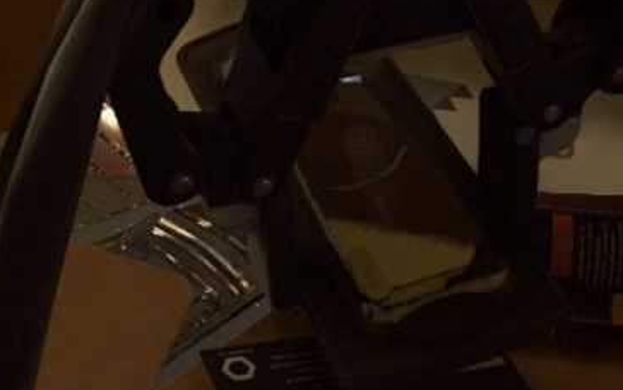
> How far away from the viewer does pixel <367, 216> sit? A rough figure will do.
34 cm
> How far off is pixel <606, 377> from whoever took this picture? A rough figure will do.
41 cm
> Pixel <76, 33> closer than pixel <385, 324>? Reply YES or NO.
YES
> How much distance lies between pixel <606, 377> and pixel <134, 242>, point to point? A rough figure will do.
15 cm
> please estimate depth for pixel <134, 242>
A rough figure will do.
41 cm
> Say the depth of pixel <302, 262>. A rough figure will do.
34 cm
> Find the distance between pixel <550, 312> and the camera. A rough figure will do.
32 cm
